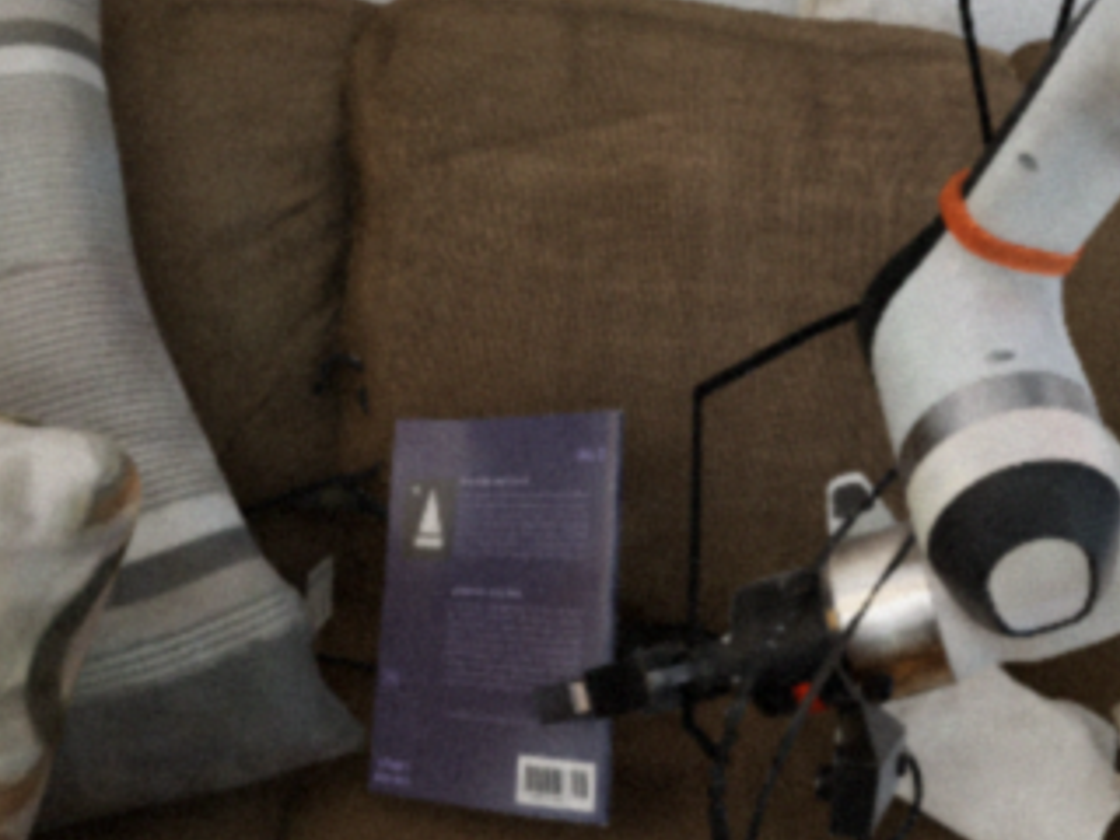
> What is the true length of the purple book seen at (505, 547), not its size in pixels? Measure in inches.
9.2
> Let me know the depth of the purple book seen at (505, 547). Measure in inches.
24.4
